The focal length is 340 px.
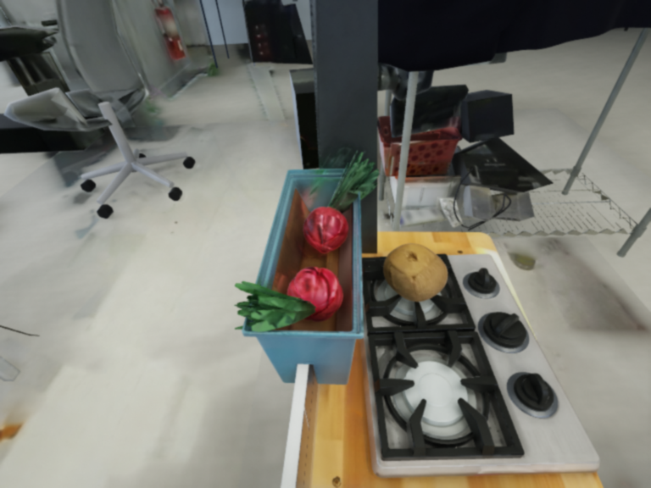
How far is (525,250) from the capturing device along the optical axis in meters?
1.38

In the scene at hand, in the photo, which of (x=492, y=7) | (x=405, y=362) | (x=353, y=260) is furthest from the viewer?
(x=492, y=7)

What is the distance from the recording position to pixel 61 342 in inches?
45.76

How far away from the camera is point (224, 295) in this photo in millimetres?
1284

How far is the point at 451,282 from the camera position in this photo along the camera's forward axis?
1.619ft

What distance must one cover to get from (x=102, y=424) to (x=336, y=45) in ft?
3.71

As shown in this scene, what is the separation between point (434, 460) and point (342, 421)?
3.96 inches

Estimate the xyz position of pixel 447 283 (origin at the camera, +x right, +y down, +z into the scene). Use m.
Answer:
(0.187, 0.060, 0.515)

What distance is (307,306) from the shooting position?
0.989 ft

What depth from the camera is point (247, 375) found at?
3.407 ft

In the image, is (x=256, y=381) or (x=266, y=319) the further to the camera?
(x=256, y=381)

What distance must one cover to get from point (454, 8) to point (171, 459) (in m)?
1.30

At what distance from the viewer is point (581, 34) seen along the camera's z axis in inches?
32.20

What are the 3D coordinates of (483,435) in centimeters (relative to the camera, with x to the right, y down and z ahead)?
(15.5, 18.7, 33.0)

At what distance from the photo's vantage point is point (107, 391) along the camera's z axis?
3.356ft

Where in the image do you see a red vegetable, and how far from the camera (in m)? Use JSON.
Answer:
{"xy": [308, 291], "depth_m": 0.308}

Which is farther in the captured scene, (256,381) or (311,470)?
(256,381)

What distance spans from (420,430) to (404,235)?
345mm
